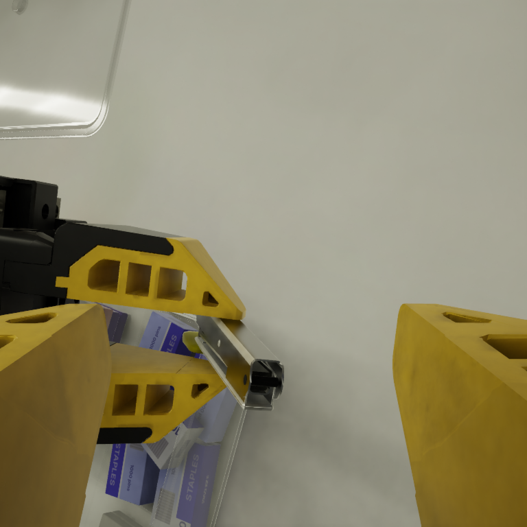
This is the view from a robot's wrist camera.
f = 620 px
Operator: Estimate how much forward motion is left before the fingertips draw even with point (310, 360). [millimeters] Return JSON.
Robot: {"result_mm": 171}
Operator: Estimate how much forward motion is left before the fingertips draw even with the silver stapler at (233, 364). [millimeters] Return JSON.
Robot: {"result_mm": 72}
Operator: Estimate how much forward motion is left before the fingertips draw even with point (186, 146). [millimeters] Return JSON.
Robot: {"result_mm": 300}
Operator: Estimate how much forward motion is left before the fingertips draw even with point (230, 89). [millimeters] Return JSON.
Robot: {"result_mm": 306}
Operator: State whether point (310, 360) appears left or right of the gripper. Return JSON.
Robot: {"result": "right"}
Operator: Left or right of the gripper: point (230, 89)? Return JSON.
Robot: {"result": "left"}
